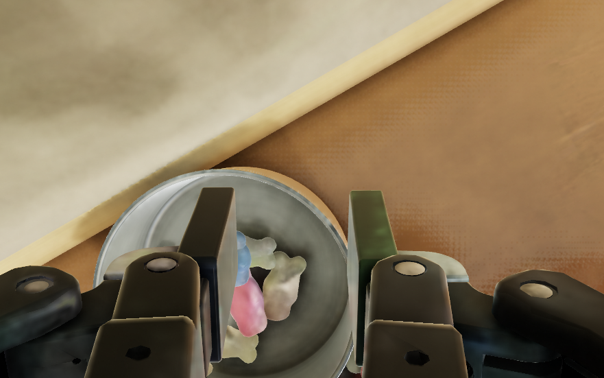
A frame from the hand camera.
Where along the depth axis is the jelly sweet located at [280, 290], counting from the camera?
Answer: 23.9 centimeters
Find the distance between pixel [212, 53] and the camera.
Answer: 14.9 centimeters
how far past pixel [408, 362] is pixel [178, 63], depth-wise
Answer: 6.6 centimeters
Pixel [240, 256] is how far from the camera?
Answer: 23.1 centimeters
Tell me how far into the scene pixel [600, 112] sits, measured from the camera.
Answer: 24.7 centimeters
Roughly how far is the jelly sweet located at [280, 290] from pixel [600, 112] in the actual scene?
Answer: 13.3 centimeters
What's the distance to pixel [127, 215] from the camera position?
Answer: 21.0 centimeters
